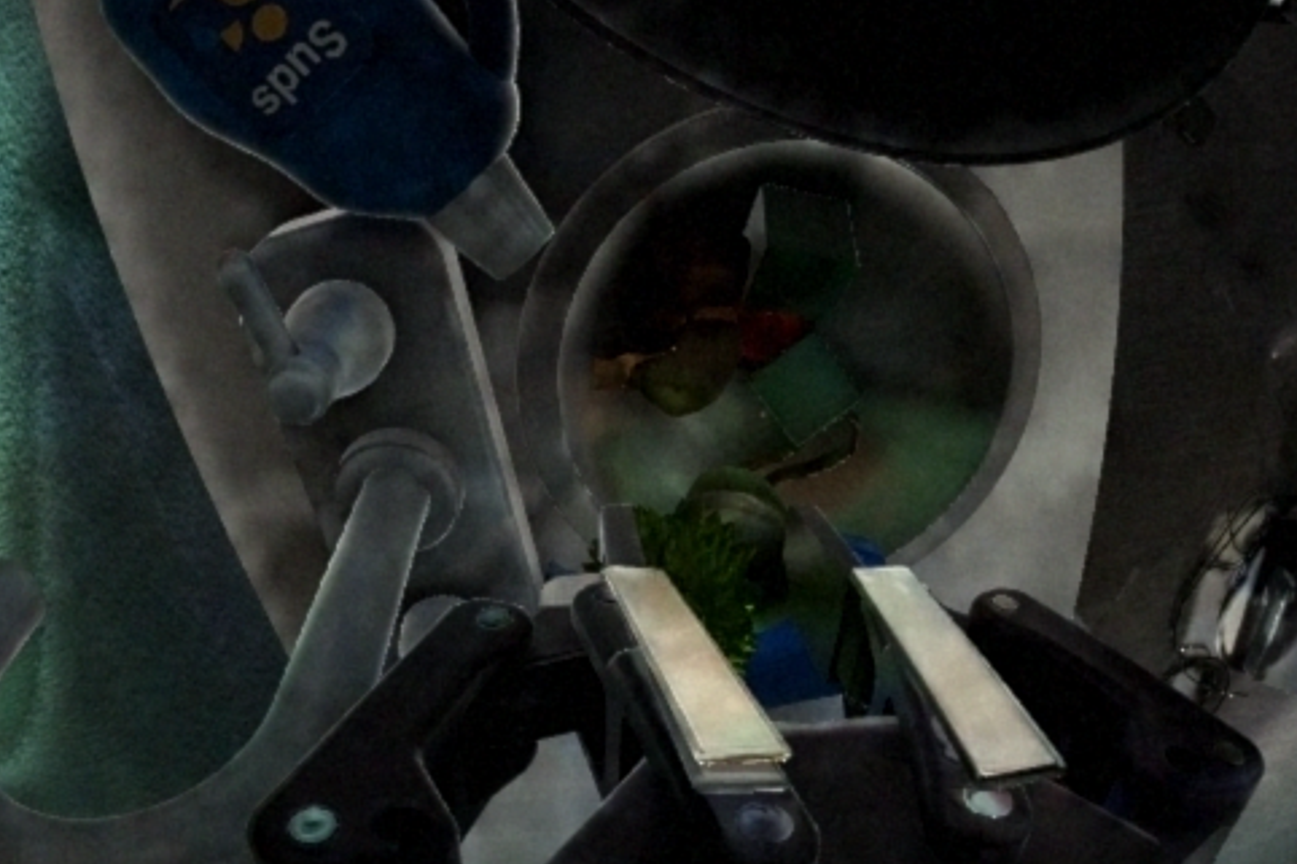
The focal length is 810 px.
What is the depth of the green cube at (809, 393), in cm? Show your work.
Physical size ≈ 2.9 cm
Endpoints: (780, 355), (831, 423)
Apparent size = √((831 - 780)² + (423 - 355)²) = 85 px
Distance = focal length × physical size / apparent size = 810 × 2.9 / 85 = 27.6 cm
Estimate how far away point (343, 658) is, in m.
0.153
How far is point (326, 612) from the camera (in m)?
0.164
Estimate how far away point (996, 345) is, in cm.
22.3
